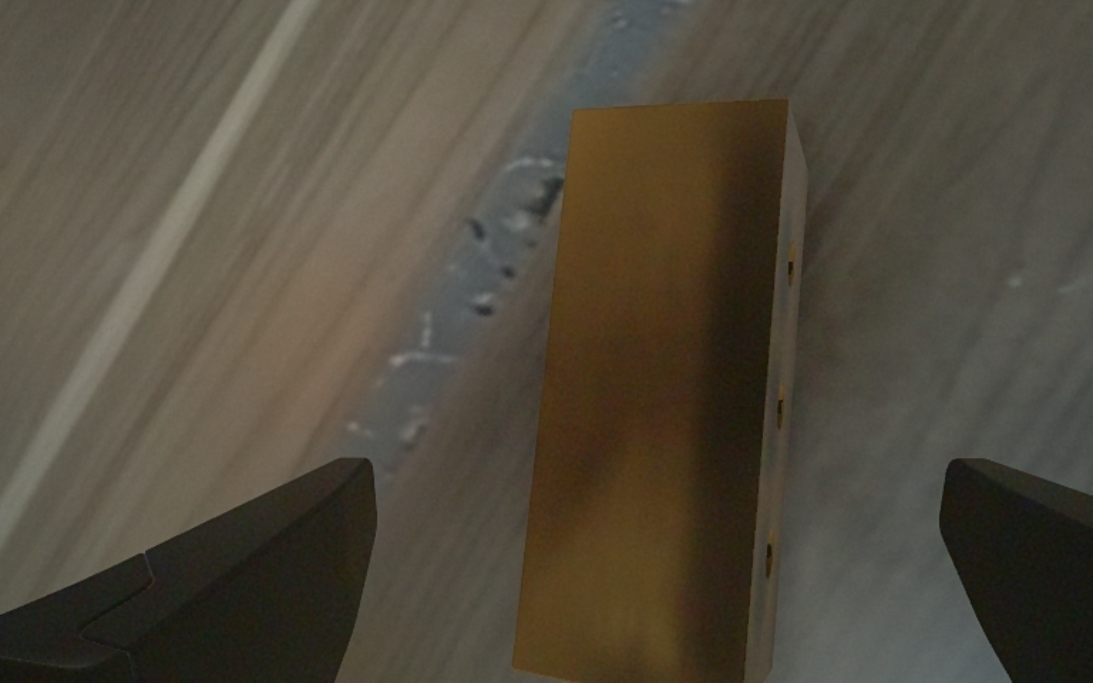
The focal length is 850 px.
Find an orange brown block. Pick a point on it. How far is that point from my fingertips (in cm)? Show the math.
Where the fingertips would meet: at (655, 498), depth ≈ 11.0 cm
Orange brown block: at (668, 602), depth ≈ 14.1 cm
Forward = object depth - fingertip depth = 14.1 - 11.0 = 3.1 cm
Right of the fingertips ≈ 0.6 cm
Down from the fingertips ≈ 2.3 cm
Total distance = √(forward² + right² + down²) = √(3.1² + 0.6² + 2.3²) = 3.9 cm
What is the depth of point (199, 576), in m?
0.070
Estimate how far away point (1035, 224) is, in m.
0.164
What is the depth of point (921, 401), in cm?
16.7
